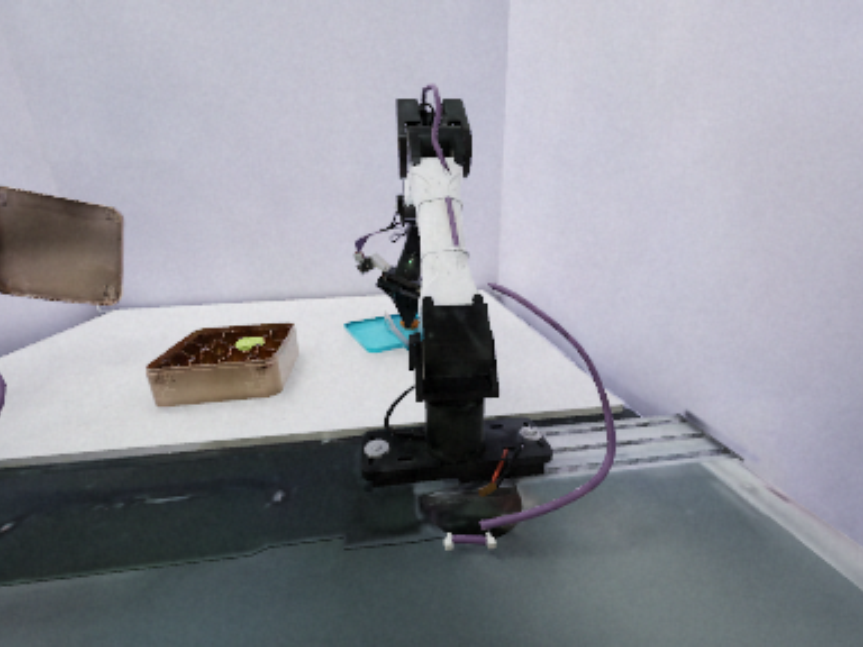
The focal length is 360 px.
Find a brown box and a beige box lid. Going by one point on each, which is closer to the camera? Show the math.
Brown box: pixel (180, 385), depth ~ 51.4 cm
Beige box lid: pixel (64, 259), depth ~ 64.9 cm
Comparison: 51.4 < 64.9
Closer: brown box
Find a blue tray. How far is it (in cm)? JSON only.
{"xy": [369, 340], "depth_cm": 74.6}
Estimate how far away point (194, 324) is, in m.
0.90
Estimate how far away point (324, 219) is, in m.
1.05
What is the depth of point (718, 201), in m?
0.41
